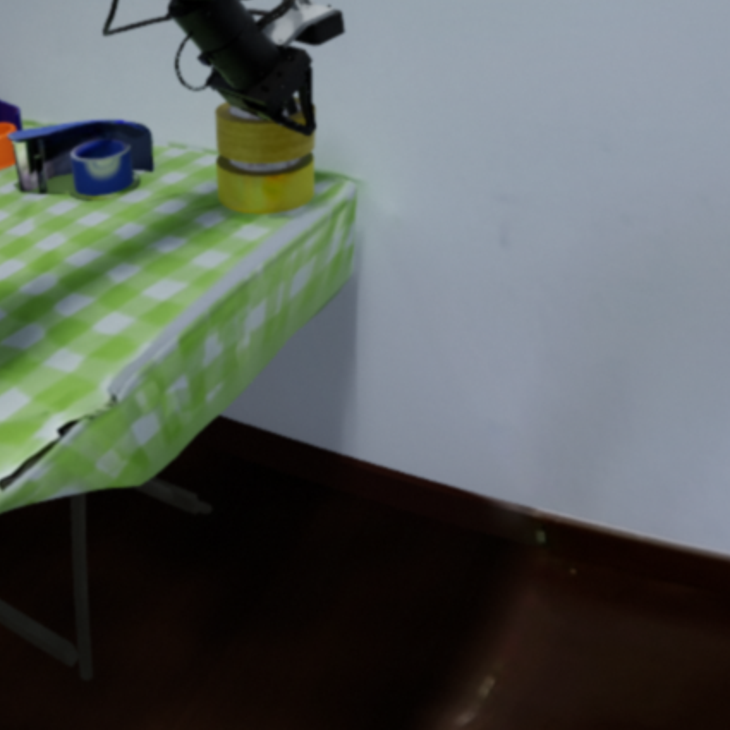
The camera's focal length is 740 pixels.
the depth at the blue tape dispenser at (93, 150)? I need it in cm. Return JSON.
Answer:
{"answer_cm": 82.5}
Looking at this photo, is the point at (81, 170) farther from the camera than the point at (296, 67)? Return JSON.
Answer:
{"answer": true}
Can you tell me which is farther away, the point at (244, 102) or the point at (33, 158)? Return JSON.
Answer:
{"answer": "point at (33, 158)"}
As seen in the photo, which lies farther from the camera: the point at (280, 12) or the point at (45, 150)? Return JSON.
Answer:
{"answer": "point at (45, 150)"}
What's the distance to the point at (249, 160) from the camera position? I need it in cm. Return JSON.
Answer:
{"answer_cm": 73.5}
